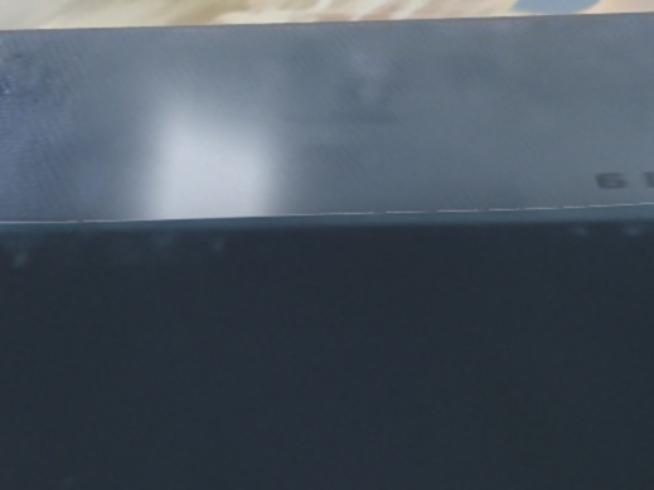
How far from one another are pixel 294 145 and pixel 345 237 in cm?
2.6

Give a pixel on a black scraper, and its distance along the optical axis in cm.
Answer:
(606, 270), 20.1 cm

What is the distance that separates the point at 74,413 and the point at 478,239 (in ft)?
0.214

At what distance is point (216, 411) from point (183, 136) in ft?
0.201

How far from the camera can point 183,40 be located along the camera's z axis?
246 mm

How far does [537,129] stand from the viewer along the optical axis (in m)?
0.229

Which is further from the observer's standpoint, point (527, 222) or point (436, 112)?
point (436, 112)

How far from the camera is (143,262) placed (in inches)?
7.98

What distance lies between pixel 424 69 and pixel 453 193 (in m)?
0.031

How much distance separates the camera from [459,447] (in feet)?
0.582

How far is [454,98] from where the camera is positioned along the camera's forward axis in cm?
23.4

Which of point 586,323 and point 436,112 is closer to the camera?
point 586,323

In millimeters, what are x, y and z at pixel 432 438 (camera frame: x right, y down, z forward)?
(14, 25, 179)

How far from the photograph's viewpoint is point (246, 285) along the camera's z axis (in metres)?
0.199

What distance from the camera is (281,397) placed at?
0.603ft

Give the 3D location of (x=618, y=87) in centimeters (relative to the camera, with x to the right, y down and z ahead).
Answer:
(5.0, -2.7, 23.6)

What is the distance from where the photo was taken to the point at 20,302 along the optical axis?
19.7cm
